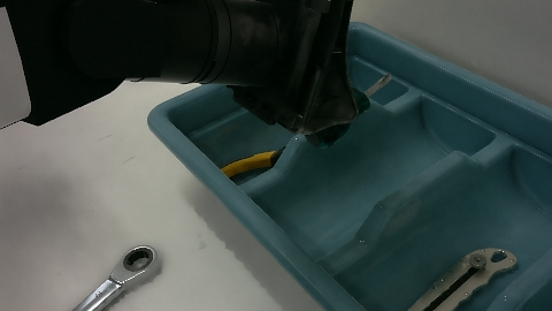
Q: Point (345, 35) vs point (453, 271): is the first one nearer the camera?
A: Yes.
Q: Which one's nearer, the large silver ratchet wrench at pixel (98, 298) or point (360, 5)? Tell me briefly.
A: I'd say the large silver ratchet wrench at pixel (98, 298).
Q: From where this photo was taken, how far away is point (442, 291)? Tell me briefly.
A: Approximately 445 mm.
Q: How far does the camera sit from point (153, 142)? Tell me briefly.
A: 682 mm.
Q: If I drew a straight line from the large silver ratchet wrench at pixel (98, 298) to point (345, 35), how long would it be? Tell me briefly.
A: I get 326 mm.
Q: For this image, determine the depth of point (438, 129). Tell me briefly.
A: It's roughly 587 mm from the lens.
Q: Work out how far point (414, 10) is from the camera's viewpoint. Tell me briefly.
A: Its depth is about 605 mm.
